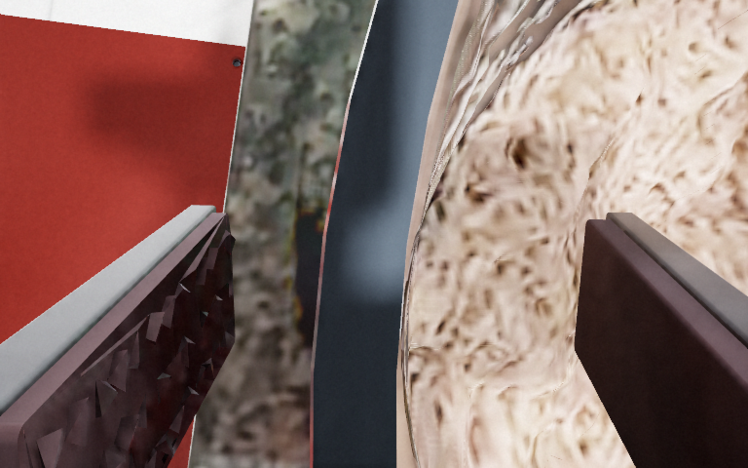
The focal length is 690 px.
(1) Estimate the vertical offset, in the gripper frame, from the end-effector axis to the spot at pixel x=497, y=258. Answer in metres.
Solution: Move 0.011 m down.
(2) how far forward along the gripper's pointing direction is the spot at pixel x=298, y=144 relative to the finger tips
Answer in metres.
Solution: Still 0.118 m.
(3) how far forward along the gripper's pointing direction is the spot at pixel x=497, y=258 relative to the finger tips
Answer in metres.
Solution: Still 0.044 m.
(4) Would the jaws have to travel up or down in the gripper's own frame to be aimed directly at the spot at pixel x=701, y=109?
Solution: You'd move up.
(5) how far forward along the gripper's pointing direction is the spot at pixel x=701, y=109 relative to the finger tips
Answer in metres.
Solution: Still 0.079 m.
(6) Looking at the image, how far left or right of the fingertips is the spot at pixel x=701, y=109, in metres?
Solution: That's 0.070 m to the right.
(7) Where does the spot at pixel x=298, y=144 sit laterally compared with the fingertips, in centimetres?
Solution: About 3.3 cm to the left, I think.
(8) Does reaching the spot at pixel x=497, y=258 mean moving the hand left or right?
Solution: I'd say right.
